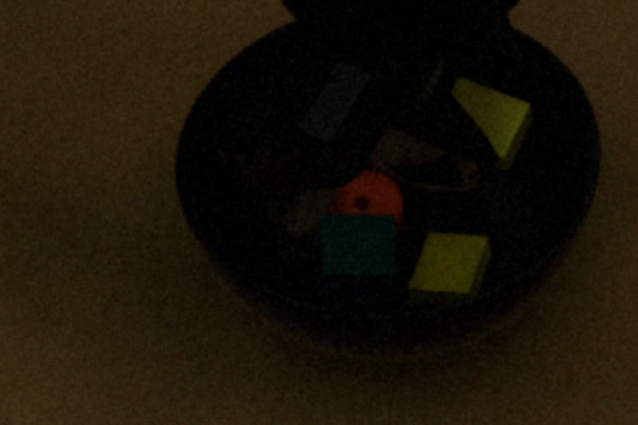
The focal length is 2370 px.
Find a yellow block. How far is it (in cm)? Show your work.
Position in the image: (458, 272)
Opposite edges: (419, 259), (482, 280)
Size in the image = √((482 − 419)² + (280 − 259)²) = 66 px
True size ≈ 2.8 cm
Depth = focal length × true size ÷ size in the image = 2370 × 2.8 ÷ 66 = 100.5 cm
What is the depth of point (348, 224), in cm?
98.0
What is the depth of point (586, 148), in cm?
97.5
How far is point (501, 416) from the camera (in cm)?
95.2
